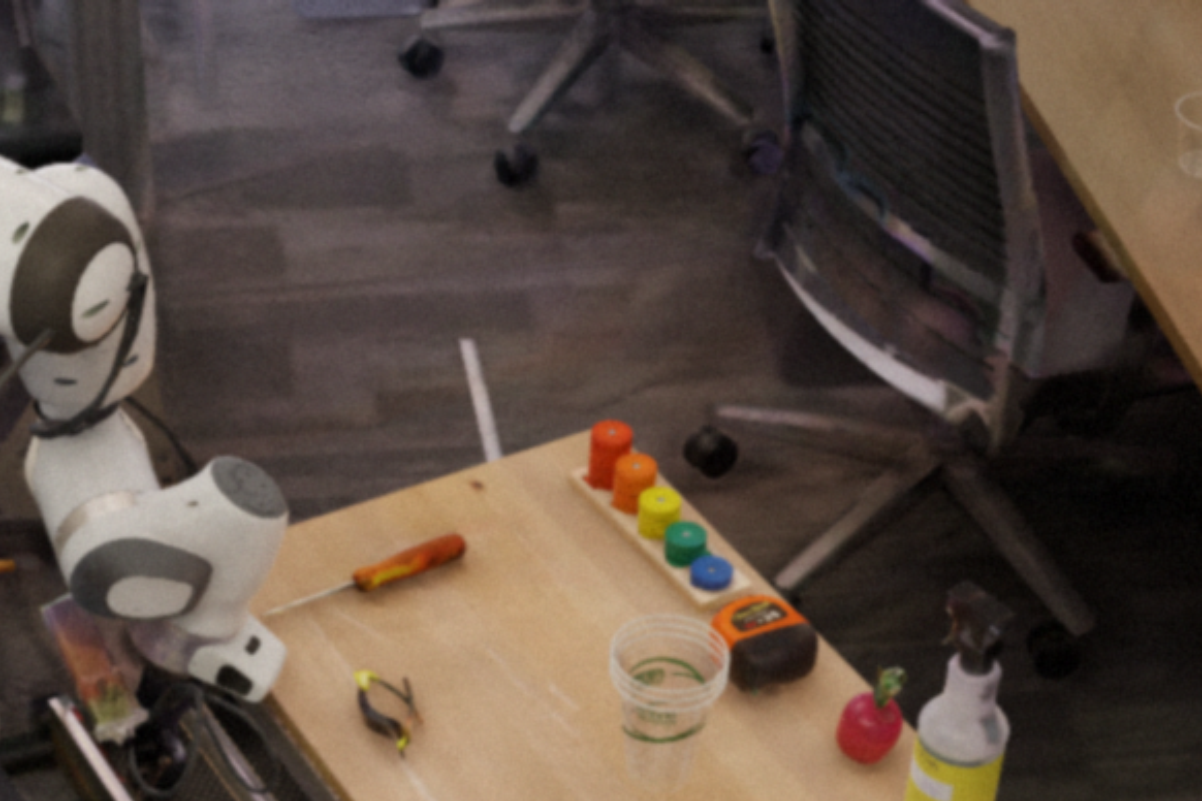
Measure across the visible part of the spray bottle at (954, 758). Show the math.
True size ~ 6.8 cm
Edge pixels: (913, 750), (1001, 769)
Size in pixels = sqrt((1001 - 913)**2 + (769 - 750)**2) = 90 px
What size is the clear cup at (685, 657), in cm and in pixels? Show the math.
True size ~ 9.2 cm
Edge pixels: (611, 657), (729, 657)
Size in pixels = 729 - 611 = 118 px
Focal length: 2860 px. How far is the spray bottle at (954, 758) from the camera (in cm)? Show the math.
Depth = focal length * true size / size in pixels = 2860 * 6.8 / 90 = 216.1 cm
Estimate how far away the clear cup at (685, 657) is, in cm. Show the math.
Depth = focal length * true size / size in pixels = 2860 * 9.2 / 118 = 223.0 cm
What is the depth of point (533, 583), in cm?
250.3
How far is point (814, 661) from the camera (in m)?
2.401
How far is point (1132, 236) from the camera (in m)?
3.263
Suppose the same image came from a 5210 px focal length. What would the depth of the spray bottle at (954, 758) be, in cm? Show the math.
Depth = focal length * true size / size in pixels = 5210 * 6.8 / 90 = 393.6 cm
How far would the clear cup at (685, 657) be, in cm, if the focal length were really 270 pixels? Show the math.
Depth = focal length * true size / size in pixels = 270 * 9.2 / 118 = 21.1 cm
